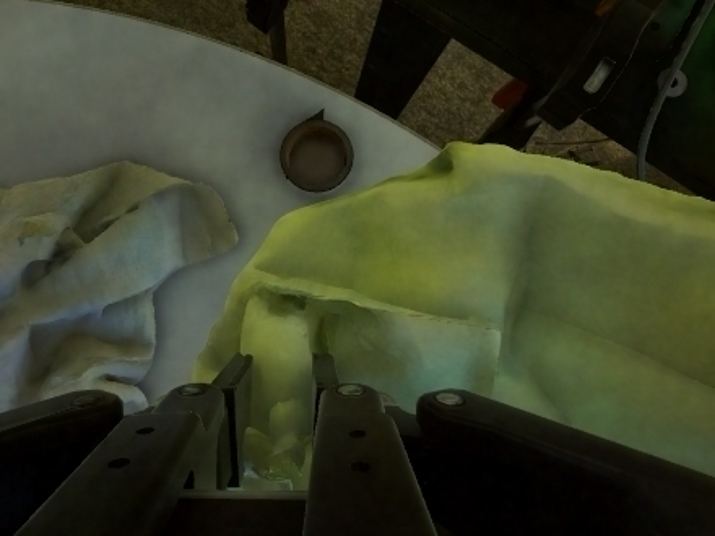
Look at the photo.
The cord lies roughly 11.8 inches from the fingertips.
